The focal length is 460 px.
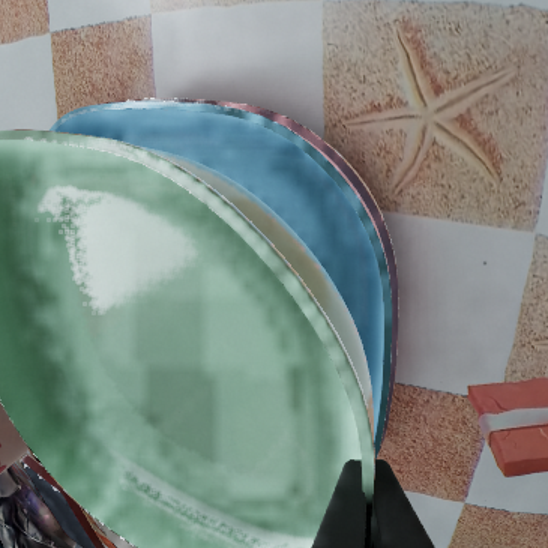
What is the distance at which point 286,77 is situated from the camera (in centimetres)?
13.2

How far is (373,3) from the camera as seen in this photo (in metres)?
0.108

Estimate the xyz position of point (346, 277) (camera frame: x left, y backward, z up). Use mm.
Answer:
(-22, -140, -1)

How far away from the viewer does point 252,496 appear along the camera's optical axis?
0.135 m

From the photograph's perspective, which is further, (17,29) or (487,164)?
(17,29)

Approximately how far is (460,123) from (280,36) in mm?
61

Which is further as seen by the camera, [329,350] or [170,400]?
[170,400]

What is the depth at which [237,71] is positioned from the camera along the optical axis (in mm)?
139

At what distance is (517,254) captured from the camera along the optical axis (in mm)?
122

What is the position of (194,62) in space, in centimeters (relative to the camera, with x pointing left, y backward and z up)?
(2.9, -14.5, 7.1)

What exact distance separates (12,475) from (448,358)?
1.805ft

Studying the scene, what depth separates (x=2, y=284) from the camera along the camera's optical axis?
0.145m

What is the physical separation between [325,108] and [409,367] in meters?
0.093

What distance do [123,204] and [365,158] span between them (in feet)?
0.233

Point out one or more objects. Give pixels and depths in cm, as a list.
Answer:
- green dish (162, 386): 13.1 cm

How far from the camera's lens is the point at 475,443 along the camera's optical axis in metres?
0.159

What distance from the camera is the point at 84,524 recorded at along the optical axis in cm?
43.4

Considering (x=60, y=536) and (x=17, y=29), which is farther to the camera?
(x=60, y=536)
